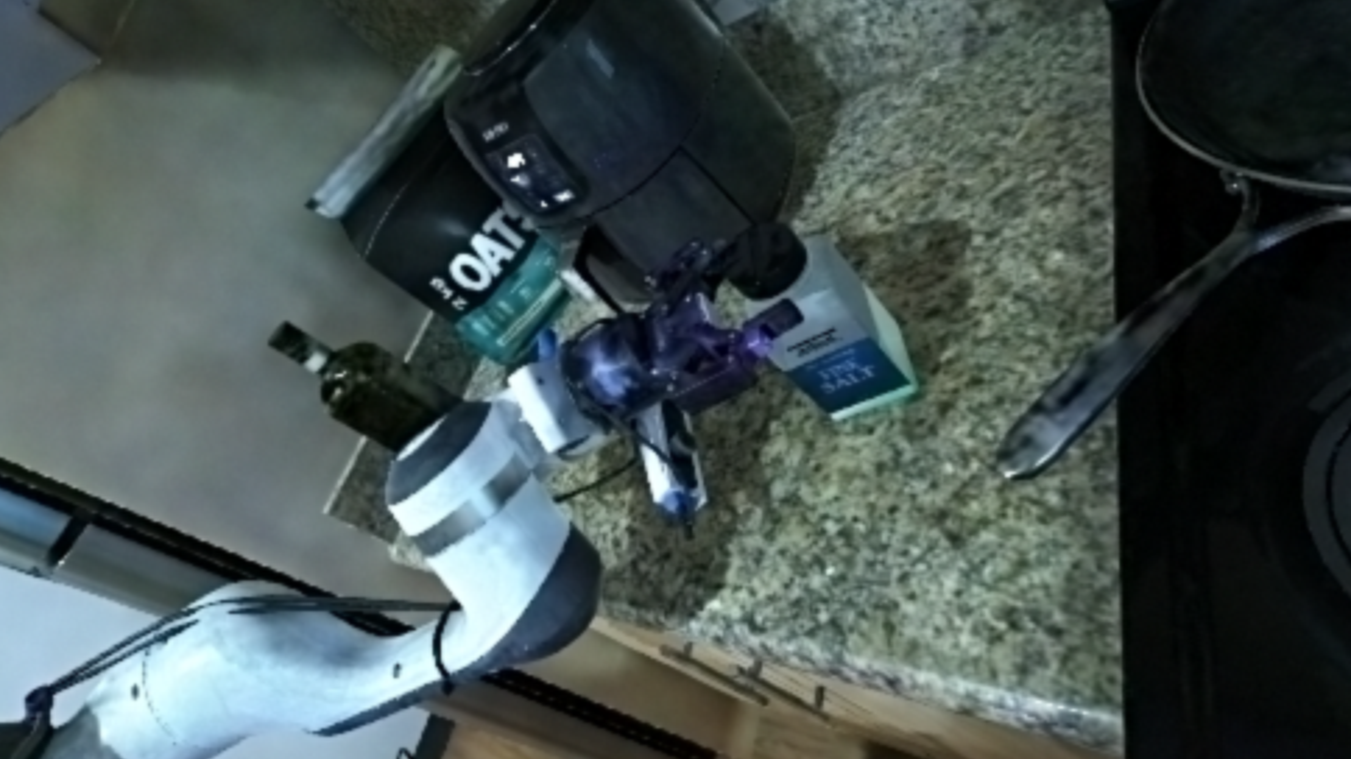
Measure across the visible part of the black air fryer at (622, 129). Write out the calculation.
Physical size ≈ 27.7 cm
Endpoints: (529, 223), (720, 32)
Size in pixels = sqrt((720 - 529)^2 + (223 - 32)^2) = 270 px
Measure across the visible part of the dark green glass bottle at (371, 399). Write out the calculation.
Physical size ≈ 8.8 cm
Endpoints: (353, 429), (398, 358)
Size in pixels = sqrt((398 - 353)^2 + (429 - 358)^2) = 84 px
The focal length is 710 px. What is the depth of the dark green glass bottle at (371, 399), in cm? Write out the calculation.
Distance from the camera = focal length * physical size / size in pixels = 710 * 8.8 / 84 = 74.4 cm
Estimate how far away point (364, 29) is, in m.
1.00
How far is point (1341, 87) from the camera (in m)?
0.40
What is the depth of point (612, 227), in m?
0.72
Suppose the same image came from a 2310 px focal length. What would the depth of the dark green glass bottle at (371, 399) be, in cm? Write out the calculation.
Distance from the camera = focal length * physical size / size in pixels = 2310 * 8.8 / 84 = 242.0 cm
